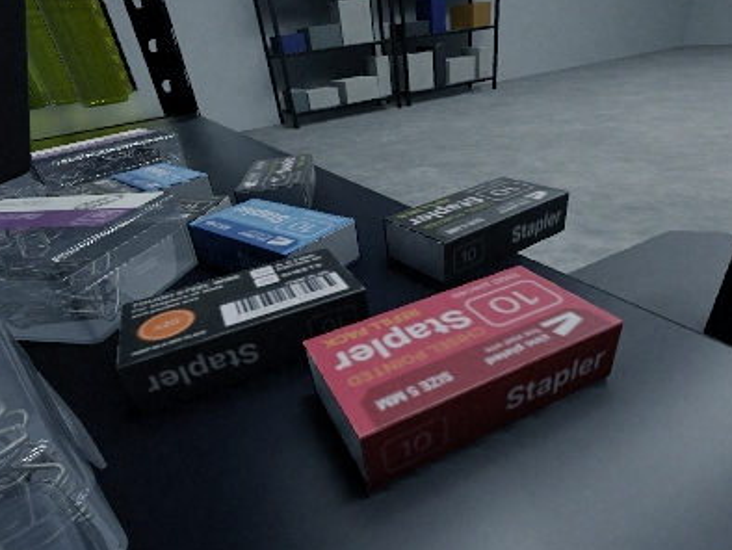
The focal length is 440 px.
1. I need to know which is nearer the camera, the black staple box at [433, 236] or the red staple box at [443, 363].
the red staple box
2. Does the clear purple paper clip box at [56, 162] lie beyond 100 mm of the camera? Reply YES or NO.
YES
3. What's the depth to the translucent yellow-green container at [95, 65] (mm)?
about 834 mm
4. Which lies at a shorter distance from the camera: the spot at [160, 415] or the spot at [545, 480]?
the spot at [545, 480]
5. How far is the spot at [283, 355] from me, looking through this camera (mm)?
about 94 mm
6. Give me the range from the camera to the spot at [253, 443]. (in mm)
about 77 mm
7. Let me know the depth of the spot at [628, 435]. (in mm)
about 67 mm
